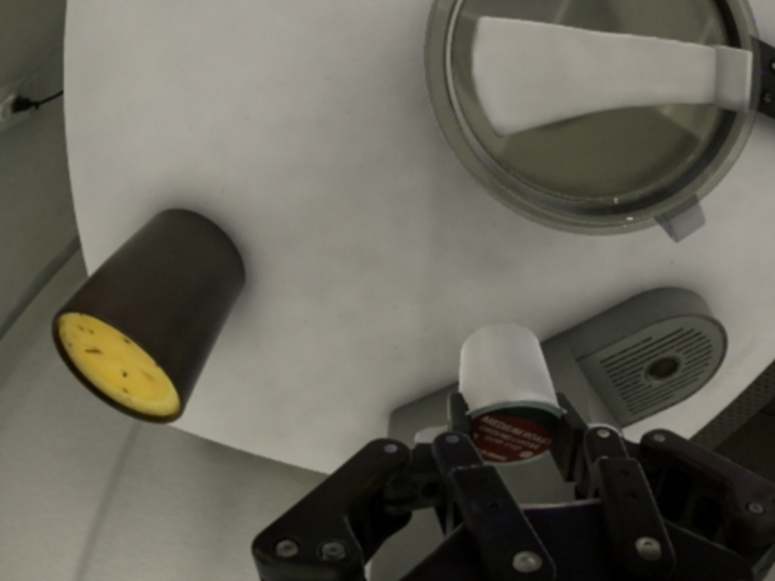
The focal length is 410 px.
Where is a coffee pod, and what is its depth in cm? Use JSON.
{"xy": [525, 430], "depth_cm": 14.6}
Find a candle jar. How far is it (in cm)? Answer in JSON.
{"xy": [178, 297], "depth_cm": 17.9}
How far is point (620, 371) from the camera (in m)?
0.26
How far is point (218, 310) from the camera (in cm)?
21.1
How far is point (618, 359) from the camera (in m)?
0.25
